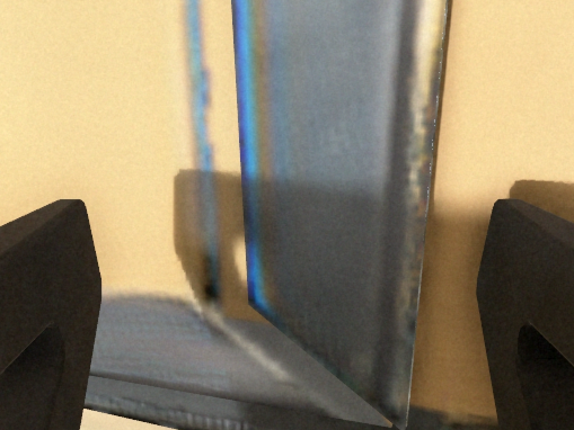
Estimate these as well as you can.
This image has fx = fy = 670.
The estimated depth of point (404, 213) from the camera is 3.5 inches.
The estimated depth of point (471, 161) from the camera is 3.4 inches.
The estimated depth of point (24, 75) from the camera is 3.8 inches.
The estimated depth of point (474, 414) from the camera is 4.1 inches.
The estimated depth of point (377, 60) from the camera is 3.2 inches.
